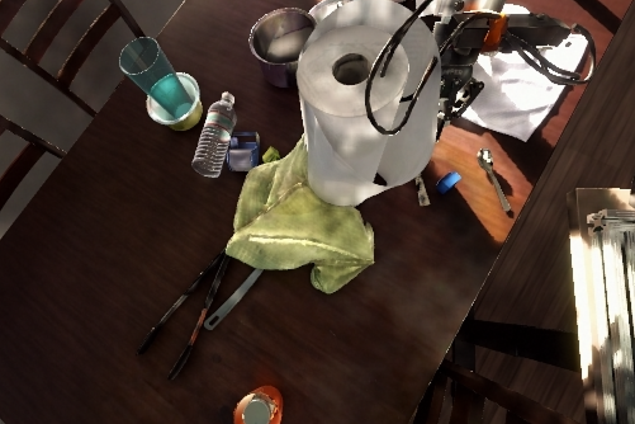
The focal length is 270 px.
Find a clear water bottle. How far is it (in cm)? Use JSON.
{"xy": [214, 137], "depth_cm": 59.4}
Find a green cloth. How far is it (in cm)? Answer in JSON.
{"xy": [316, 227], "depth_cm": 52.1}
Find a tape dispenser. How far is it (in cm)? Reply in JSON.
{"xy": [247, 161], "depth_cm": 59.2}
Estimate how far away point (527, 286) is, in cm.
117.3
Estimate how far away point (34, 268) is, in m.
0.66
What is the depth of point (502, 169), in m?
0.55
